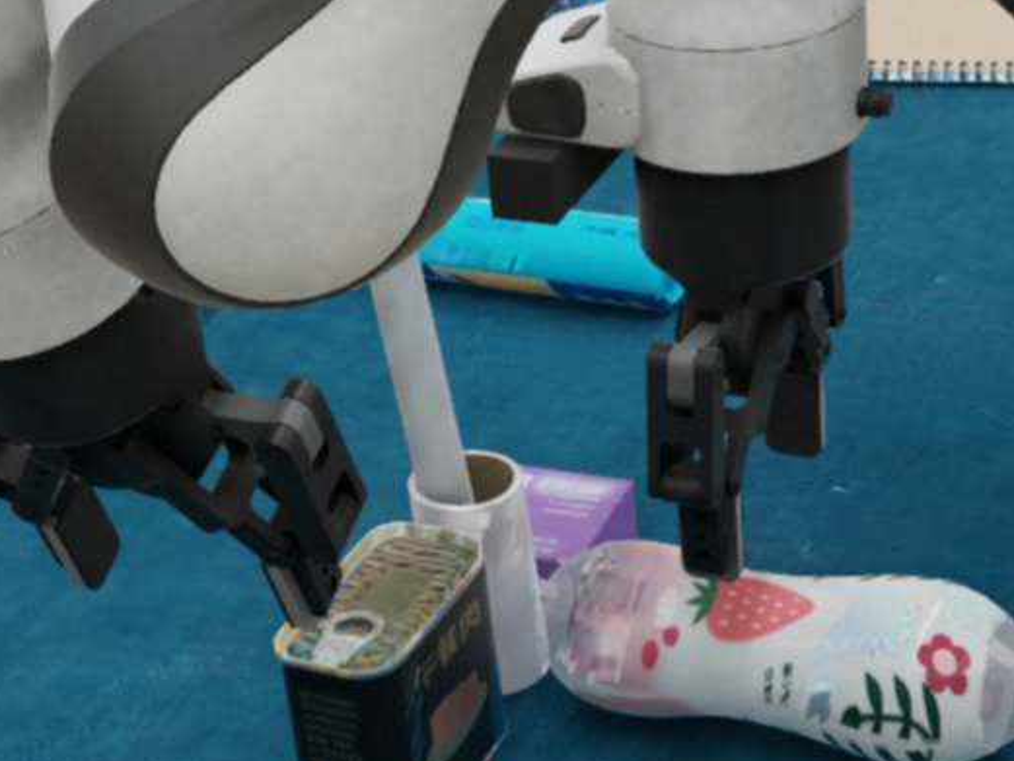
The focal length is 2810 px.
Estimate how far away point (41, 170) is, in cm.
73.6
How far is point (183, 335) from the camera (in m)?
0.81
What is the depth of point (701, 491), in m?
0.98
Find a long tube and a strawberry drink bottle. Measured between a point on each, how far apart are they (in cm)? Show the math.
Long tube: pixel (394, 310), depth ~ 108.0 cm
Strawberry drink bottle: pixel (767, 658), depth ~ 105.7 cm
Difference in the image plane ~ 19.1 cm
Depth difference = 108.0 - 105.7 = 2.3 cm
Distance = sqrt(difference in the image plane**2 + depth difference**2) = sqrt(19.1**2 + 2.3**2) = 19.2 cm
